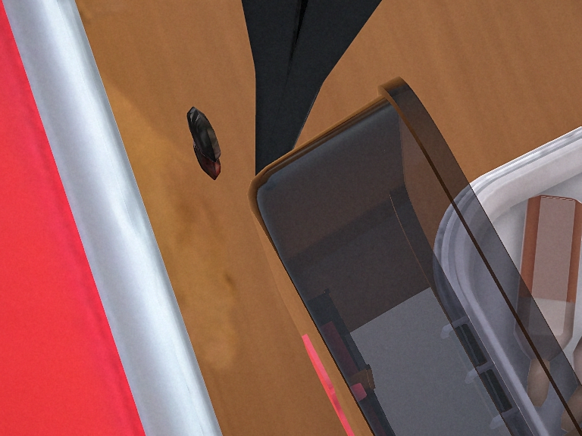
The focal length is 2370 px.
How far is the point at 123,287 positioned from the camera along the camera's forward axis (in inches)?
22.04

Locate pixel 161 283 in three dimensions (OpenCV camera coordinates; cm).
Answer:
(-3.1, 1.6, 56.7)

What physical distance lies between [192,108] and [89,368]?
0.308 feet

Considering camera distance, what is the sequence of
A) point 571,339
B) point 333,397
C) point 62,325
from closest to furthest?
point 62,325
point 333,397
point 571,339

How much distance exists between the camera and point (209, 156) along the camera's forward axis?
608mm

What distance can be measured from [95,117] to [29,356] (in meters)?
0.062

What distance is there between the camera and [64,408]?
552 millimetres

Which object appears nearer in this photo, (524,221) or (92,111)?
(92,111)

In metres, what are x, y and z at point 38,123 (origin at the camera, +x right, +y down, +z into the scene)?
(-0.061, -0.023, 0.571)

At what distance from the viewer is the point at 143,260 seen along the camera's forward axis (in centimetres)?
56.6

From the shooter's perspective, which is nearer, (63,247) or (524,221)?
(63,247)

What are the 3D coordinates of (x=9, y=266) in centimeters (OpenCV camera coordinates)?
(-6.7, 1.1, 56.1)

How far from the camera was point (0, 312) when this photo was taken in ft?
1.832

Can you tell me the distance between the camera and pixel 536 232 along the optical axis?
2.355 ft

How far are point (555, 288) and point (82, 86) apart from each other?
0.196m

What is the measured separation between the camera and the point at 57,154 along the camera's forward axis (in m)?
0.568

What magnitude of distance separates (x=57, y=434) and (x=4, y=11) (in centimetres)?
10.6

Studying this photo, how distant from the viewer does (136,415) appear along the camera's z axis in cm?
55.2

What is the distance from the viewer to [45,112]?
571 millimetres

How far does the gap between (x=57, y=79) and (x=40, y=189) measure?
28mm

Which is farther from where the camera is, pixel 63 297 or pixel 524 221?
pixel 524 221

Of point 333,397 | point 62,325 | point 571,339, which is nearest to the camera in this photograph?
point 62,325
